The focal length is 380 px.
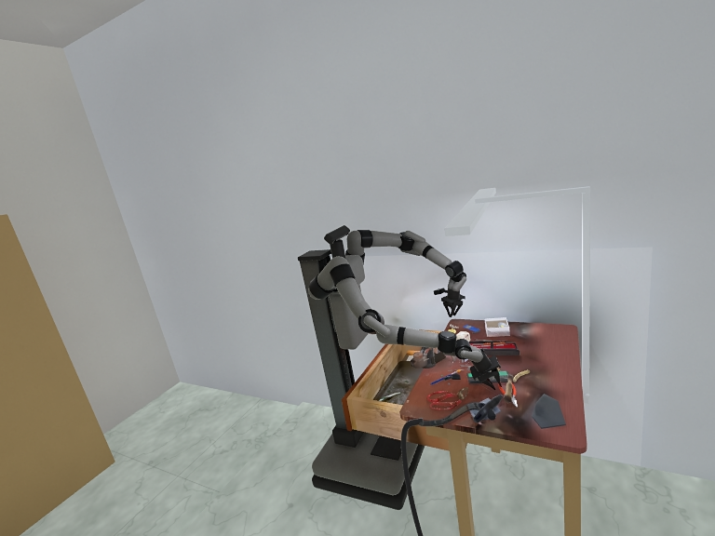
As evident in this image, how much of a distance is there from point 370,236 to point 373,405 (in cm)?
74.8

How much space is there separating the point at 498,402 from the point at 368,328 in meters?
0.50

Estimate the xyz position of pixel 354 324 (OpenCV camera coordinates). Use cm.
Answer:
(-1.5, 25.6, 171.3)

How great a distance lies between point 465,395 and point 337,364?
0.70 meters

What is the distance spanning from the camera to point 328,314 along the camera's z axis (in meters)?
1.77

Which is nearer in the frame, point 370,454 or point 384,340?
point 384,340

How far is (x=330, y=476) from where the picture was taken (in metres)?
1.85

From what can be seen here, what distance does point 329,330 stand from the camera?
179.4 centimetres

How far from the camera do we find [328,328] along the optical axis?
1.79 m

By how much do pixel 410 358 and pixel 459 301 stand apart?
42.5cm

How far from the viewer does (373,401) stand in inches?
57.65

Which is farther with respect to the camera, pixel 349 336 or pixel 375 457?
pixel 375 457

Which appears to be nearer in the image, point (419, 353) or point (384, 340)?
point (384, 340)

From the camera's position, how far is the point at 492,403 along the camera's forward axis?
4.084 feet

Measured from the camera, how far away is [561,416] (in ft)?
3.84

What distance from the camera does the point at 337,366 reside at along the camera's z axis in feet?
6.05

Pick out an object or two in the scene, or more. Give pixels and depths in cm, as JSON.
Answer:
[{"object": "dark grey slab", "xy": [546, 414], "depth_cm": 118.5}, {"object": "tool pouch", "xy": [506, 350], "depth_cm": 147.3}, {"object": "hose", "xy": [437, 422], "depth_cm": 122.3}]

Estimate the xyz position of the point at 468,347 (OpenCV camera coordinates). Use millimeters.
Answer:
(381, 273, 1290)
